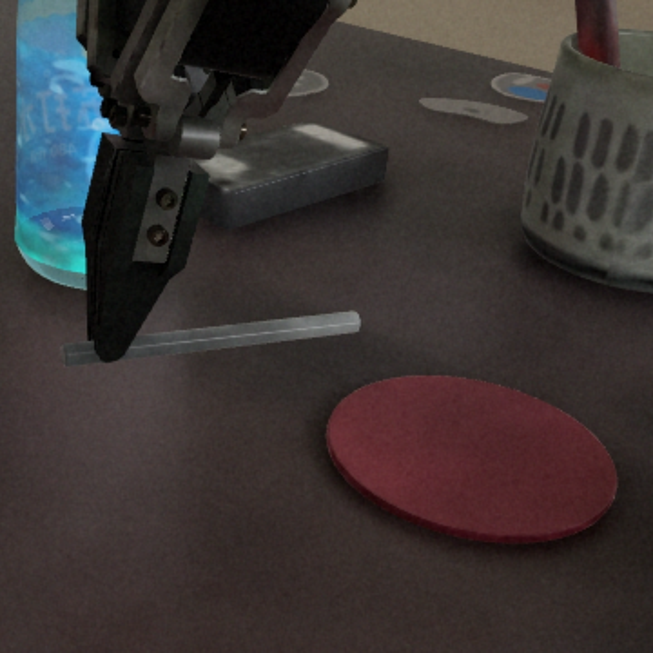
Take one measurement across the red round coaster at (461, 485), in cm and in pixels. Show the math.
Physical span ≈ 8.9 cm
Opposite edges: (328, 423), (614, 495)
Span in the image = √((614 − 328)² + (495 − 423)²) = 295 px
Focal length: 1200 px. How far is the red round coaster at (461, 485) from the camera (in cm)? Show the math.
Distance = focal length × physical span / span in the image = 1200 × 8.9 / 295 = 36.2 cm
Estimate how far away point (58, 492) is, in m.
0.34
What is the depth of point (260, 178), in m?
0.53
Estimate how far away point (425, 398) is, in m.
0.40
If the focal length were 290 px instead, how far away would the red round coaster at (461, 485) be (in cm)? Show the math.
Distance = focal length × physical span / span in the image = 290 × 8.9 / 295 = 8.7 cm
